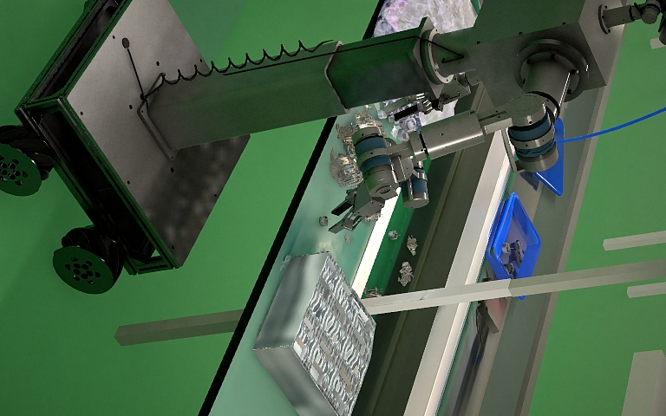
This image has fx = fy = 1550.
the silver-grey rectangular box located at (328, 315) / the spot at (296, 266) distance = 0.15 metres
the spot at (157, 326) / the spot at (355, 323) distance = 0.73 metres
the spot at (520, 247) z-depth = 4.22 metres
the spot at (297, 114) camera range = 3.89 metres
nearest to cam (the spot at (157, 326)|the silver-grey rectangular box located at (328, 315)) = the silver-grey rectangular box located at (328, 315)
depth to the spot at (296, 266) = 3.72 metres
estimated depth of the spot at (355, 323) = 3.76 metres
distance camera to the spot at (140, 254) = 4.16 metres
